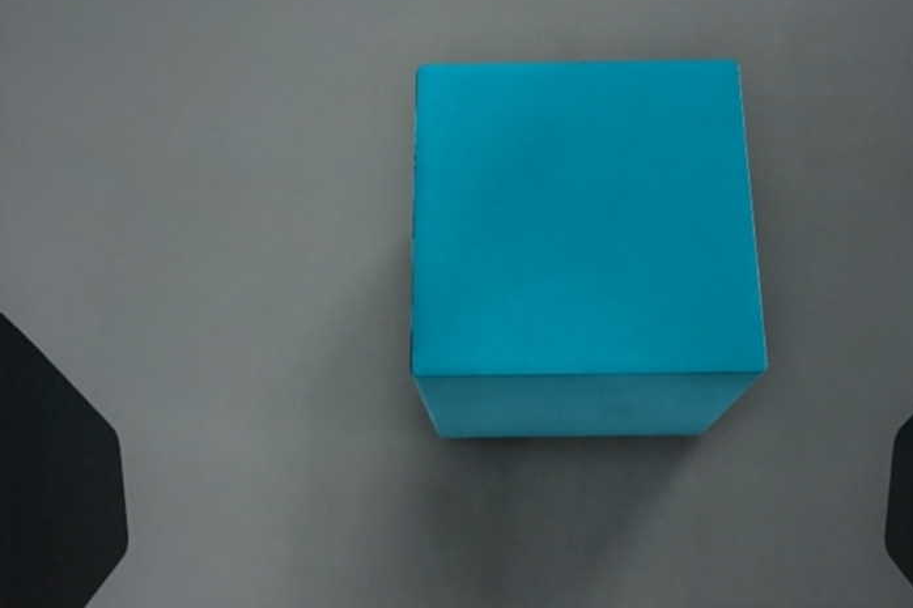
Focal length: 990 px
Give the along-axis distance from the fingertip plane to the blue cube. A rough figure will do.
About 3 centimetres
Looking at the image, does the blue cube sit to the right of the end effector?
Yes
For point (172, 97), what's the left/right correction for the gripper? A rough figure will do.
Left by 6 centimetres
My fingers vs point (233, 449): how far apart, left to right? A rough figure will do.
Left by 4 centimetres
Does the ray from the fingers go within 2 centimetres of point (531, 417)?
Yes
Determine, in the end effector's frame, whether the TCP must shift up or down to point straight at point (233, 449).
Down
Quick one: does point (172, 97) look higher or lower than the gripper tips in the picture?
Higher
